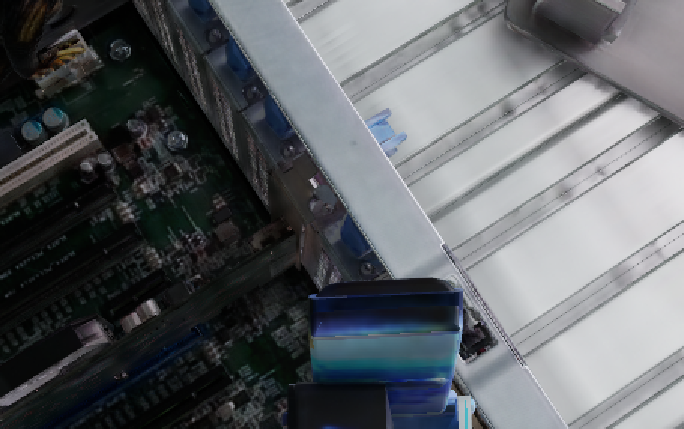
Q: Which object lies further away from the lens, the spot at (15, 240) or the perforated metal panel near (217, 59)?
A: spot at (15, 240)
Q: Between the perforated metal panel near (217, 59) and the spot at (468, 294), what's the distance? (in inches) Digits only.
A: 4.2
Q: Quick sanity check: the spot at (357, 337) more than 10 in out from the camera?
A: No
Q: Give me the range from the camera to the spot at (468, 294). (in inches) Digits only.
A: 12.4
